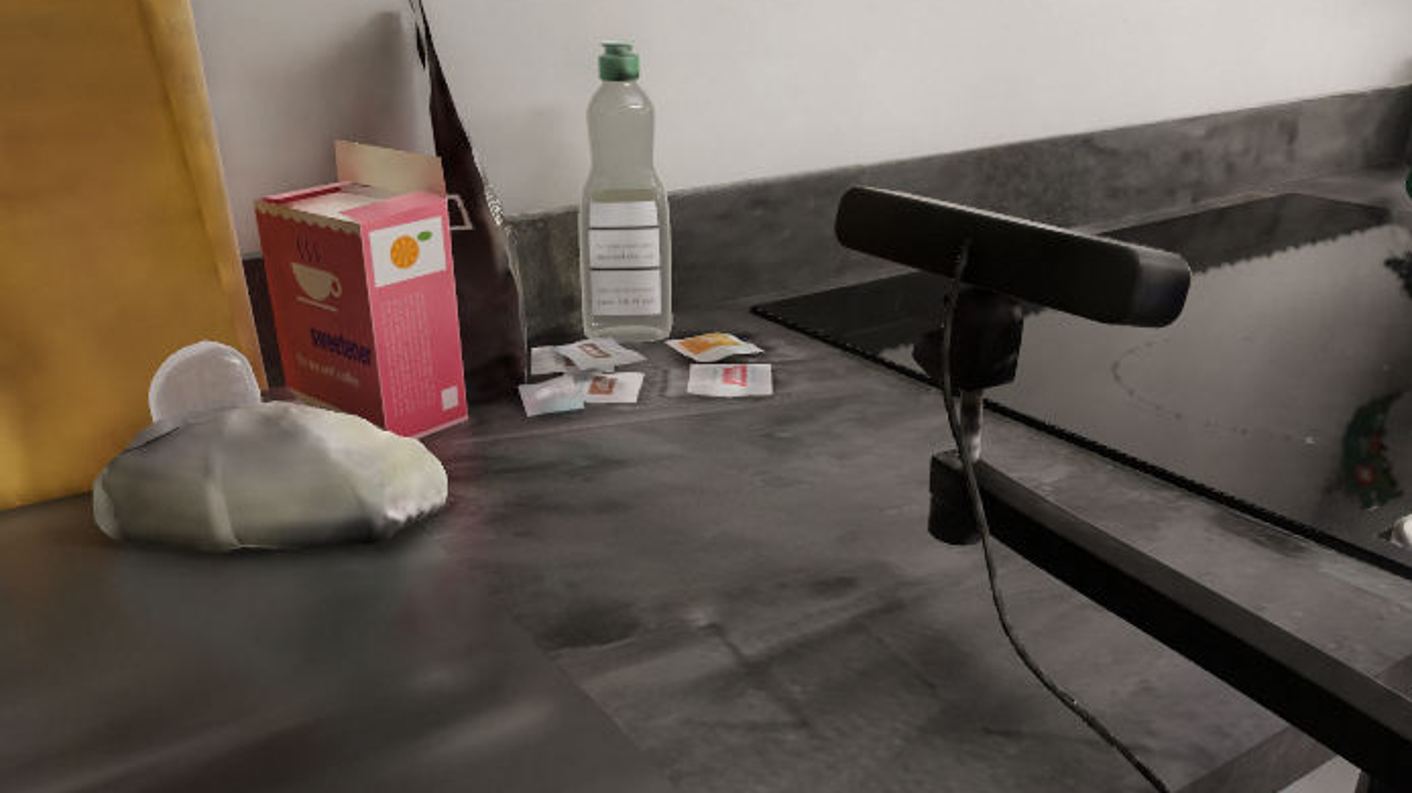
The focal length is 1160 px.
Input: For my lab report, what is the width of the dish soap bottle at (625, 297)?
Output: 2.7 inches
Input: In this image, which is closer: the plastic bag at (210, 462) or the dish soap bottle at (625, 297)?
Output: the plastic bag
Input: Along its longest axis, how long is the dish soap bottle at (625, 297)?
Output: 7.7 inches
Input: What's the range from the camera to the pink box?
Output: 27.4 inches
